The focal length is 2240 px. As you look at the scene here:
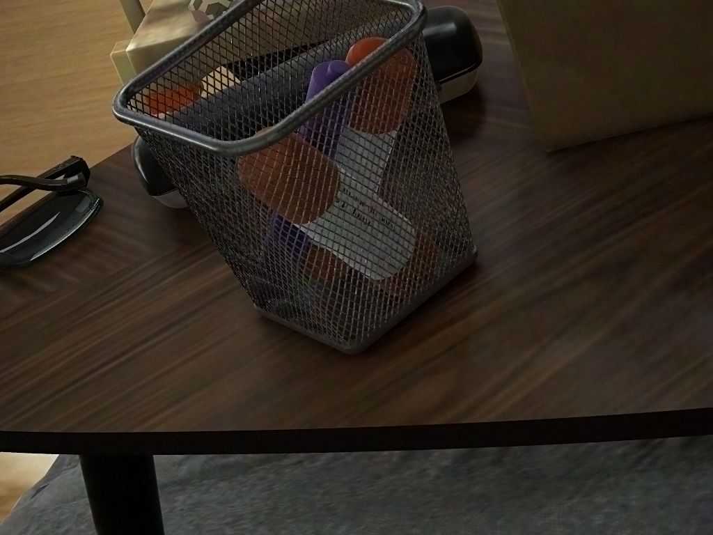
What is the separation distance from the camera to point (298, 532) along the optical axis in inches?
61.18

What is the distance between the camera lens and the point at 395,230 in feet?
2.73

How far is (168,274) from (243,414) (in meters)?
0.12

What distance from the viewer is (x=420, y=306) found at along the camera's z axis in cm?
85.0

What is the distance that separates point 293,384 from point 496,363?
0.267ft

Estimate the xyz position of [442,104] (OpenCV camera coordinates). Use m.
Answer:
(0.037, -0.071, 0.972)

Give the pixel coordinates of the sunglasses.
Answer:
[74,196]

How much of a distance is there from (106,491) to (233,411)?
147 millimetres

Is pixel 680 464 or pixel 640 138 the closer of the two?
pixel 640 138

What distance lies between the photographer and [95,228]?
3.239 ft

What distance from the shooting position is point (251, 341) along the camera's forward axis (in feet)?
2.85

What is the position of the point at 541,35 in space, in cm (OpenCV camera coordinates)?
(7.3, -9.1, 87.9)

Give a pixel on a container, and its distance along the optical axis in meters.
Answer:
[340, 326], 0.827 meters

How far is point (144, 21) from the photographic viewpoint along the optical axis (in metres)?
1.65

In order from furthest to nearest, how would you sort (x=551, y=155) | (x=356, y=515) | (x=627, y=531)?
(x=356, y=515)
(x=627, y=531)
(x=551, y=155)

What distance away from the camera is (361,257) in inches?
32.23

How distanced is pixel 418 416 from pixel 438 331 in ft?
0.16

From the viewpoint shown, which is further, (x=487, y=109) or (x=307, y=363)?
(x=487, y=109)

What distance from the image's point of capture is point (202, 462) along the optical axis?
66.55 inches
